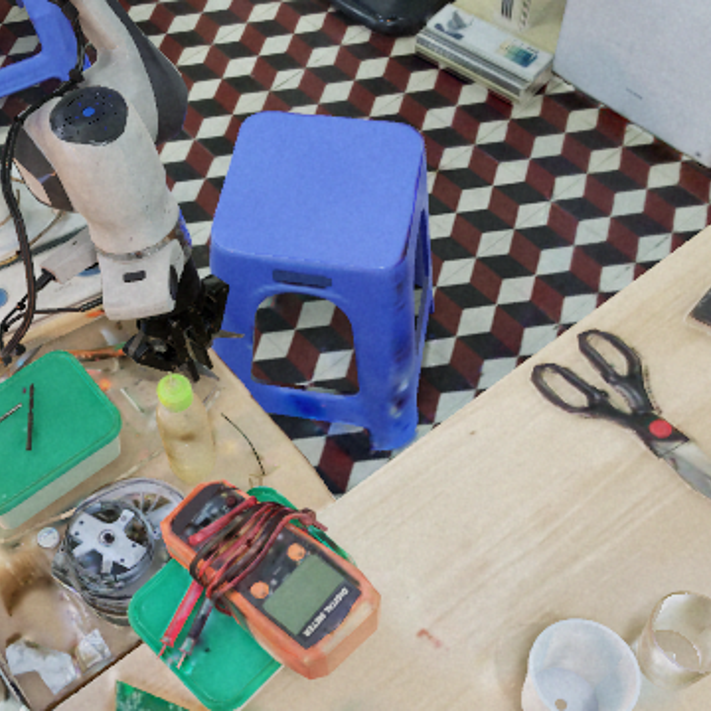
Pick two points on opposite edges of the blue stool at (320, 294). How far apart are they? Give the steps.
Actual span: about 48.2 cm
Endpoints: (309, 418), (336, 116)
Apparent span = sqrt((336 - 309)^2 + (418 - 116)^2) = 303 px
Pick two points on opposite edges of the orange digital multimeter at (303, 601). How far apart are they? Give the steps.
Actual span: about 10.0 cm
Endpoints: (260, 563), (356, 649)
Apparent span = sqrt((356 - 260)^2 + (649 - 563)^2) = 129 px
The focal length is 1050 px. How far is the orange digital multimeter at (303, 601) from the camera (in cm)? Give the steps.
Depth = focal length * actual span / apparent span = 1050 * 10.0 / 129 = 81.4 cm
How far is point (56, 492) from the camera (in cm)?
107.3
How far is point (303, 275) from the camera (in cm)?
144.6
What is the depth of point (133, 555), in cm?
99.4
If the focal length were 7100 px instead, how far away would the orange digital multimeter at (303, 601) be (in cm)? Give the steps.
Depth = focal length * actual span / apparent span = 7100 * 10.0 / 129 = 550.4 cm
